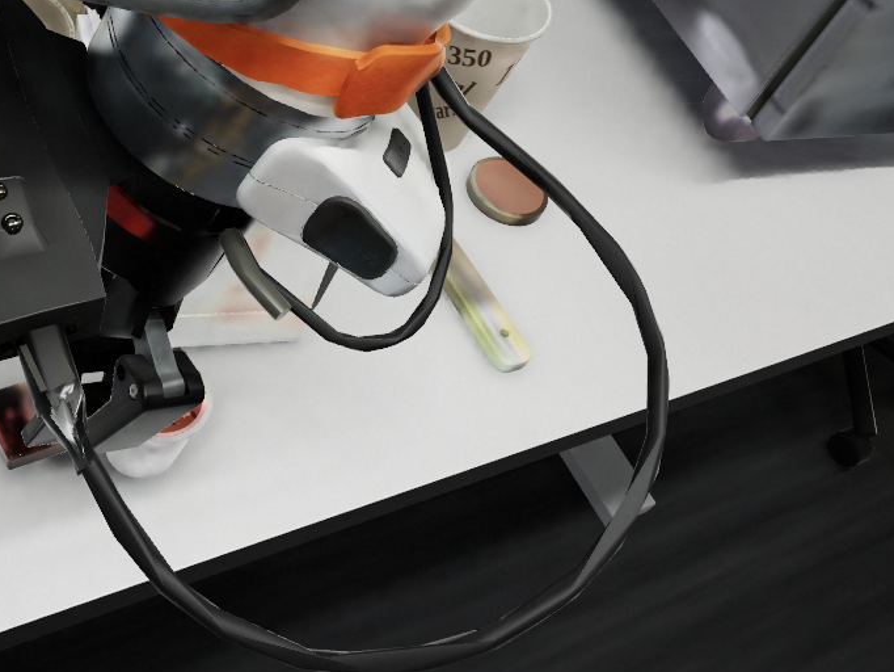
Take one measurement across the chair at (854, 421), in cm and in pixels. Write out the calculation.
Physical span ≈ 18.3 cm
Opposite edges: (847, 467), (864, 358)
Span in pixels = √((864 − 847)² + (467 − 358)²) = 110 px
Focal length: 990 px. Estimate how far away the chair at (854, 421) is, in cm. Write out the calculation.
Distance from the camera = focal length × physical span / span in pixels = 990 × 18.3 / 110 = 164.7 cm
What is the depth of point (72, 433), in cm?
24.7
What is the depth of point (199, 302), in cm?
50.9
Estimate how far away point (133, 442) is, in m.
0.390
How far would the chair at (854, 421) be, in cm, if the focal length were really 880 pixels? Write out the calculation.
Distance from the camera = focal length × physical span / span in pixels = 880 × 18.3 / 110 = 146.4 cm
